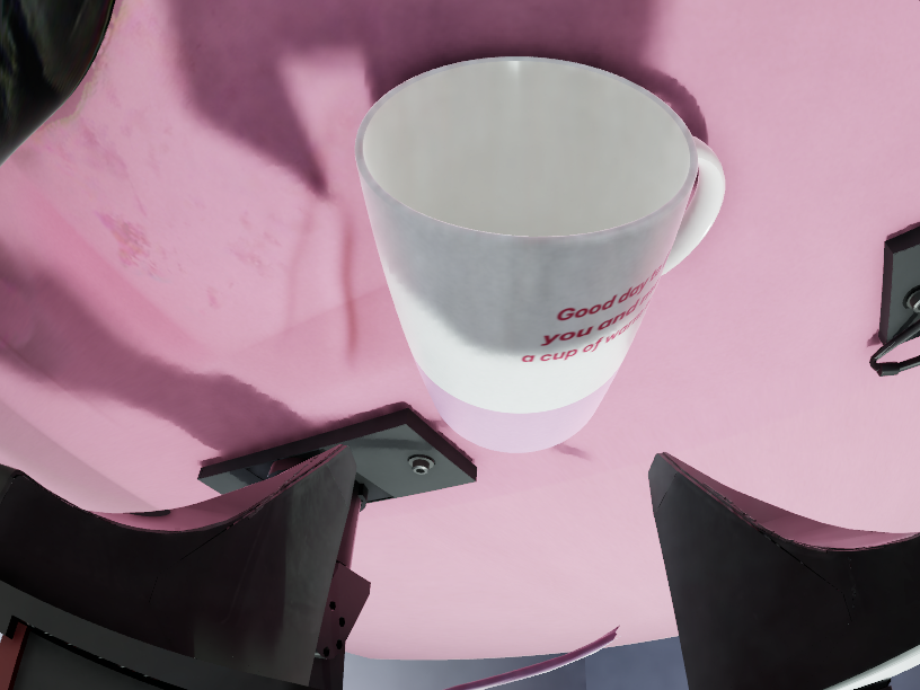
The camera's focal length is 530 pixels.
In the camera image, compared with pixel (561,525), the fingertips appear higher.
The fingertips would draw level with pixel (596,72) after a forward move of 68 mm.
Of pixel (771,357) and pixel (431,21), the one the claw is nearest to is pixel (431,21).
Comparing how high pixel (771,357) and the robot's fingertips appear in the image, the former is higher.
